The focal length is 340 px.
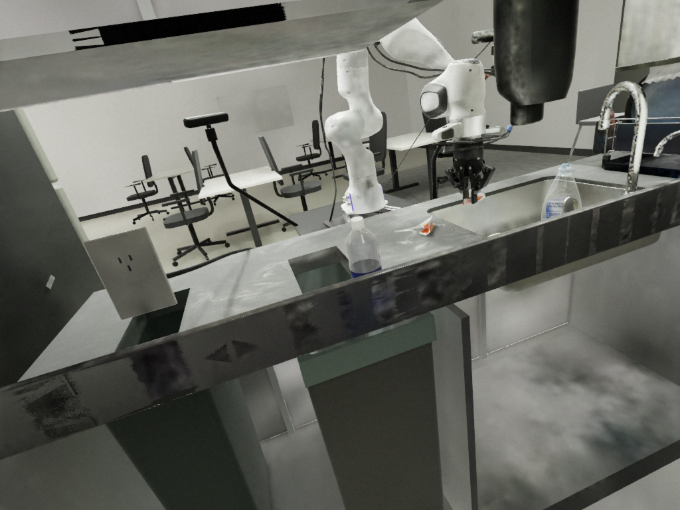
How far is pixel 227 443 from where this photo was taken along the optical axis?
2.532 feet

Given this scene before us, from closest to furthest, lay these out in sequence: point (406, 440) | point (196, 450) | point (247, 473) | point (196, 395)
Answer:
1. point (196, 395)
2. point (196, 450)
3. point (406, 440)
4. point (247, 473)

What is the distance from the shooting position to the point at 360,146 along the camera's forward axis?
1.282 m

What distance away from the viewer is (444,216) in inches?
46.47

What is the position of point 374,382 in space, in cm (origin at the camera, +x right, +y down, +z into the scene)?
(7.4, 26.9, 72.6)

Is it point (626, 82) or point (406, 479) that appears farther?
point (406, 479)

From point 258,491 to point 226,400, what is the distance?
1.053 feet

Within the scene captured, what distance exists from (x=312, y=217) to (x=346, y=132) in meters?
0.593

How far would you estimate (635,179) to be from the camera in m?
0.743

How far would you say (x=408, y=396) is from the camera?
0.770 metres

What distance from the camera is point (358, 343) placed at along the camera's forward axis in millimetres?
678

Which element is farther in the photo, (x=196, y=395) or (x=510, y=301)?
(x=510, y=301)

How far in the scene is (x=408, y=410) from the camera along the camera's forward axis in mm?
785

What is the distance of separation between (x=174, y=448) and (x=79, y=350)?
28.7 centimetres

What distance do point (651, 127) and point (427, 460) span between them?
3.758 feet

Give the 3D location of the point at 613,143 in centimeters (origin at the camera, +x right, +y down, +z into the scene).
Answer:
(92.1, -37.5, 115.9)

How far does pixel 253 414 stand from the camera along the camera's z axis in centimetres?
129.4
